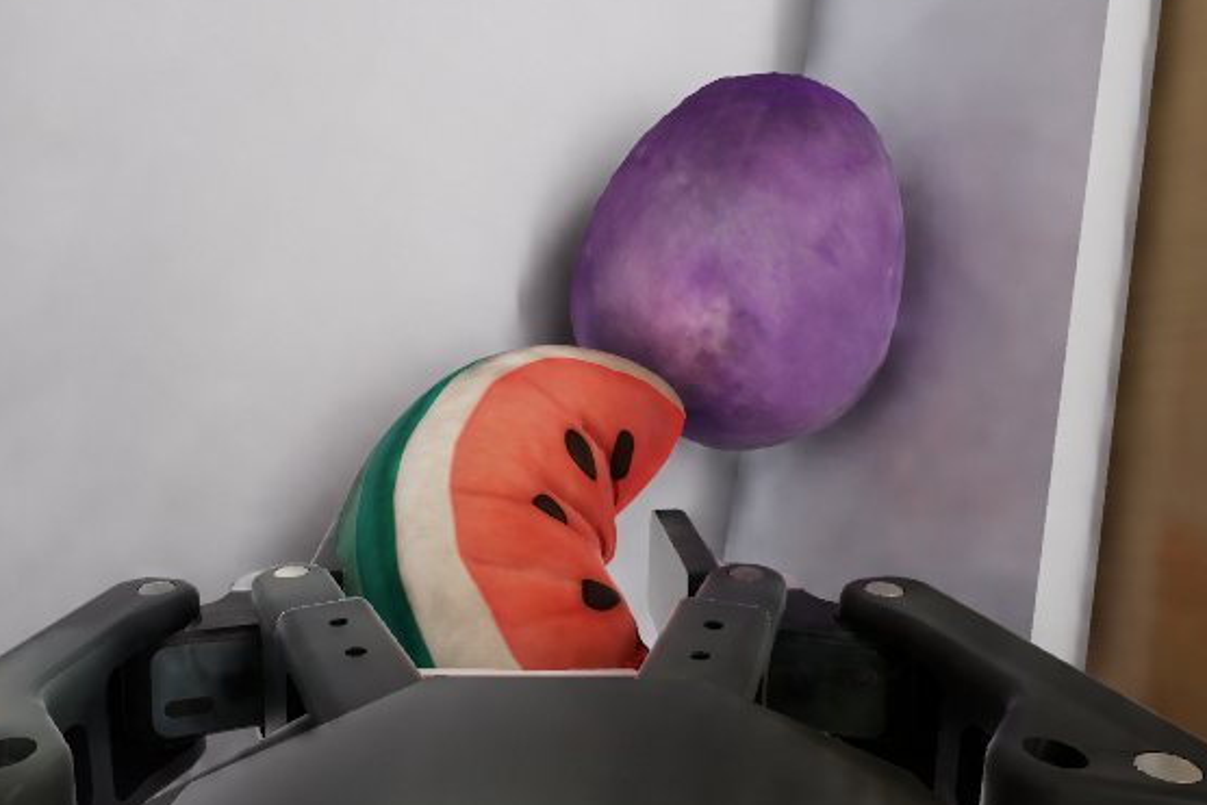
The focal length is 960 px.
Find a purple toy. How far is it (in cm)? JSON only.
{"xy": [704, 244], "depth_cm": 18.6}
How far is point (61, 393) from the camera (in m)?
0.197
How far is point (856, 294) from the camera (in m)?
0.189
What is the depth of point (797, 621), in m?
0.139
